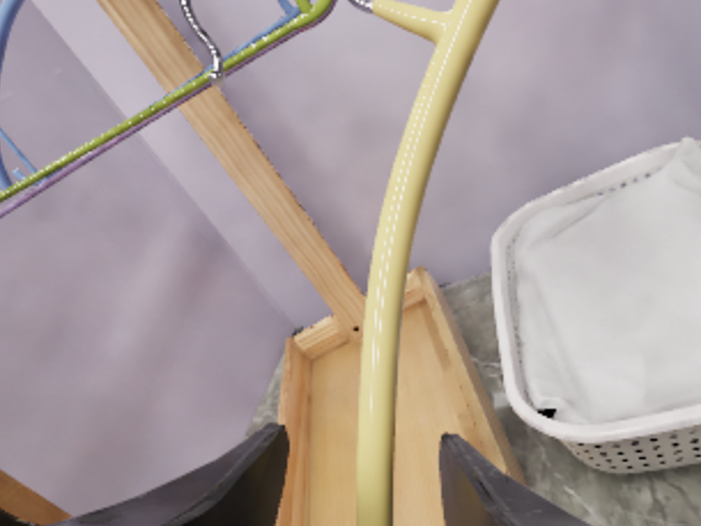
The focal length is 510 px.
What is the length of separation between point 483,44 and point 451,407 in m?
0.40

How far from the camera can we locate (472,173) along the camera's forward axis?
2.172 ft

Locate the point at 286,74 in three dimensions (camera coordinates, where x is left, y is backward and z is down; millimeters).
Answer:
(71, -654, -213)

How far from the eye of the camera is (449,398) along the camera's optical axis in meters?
0.53

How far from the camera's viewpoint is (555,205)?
0.59 meters

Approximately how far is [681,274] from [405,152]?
0.34 m

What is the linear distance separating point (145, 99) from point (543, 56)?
497 millimetres

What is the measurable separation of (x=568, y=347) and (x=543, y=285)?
9.5 centimetres

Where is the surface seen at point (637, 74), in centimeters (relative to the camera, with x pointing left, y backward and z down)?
(-31.8, -57.6, -19.7)

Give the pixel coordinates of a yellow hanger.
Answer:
[371, 458]

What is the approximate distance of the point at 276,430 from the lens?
135 mm

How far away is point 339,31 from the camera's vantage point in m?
0.62

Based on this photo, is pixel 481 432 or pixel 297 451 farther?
pixel 297 451

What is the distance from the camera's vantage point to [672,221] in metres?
0.43

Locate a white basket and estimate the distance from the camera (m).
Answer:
(667, 423), 0.285 m

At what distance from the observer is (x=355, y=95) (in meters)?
0.65

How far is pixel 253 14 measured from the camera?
629 millimetres
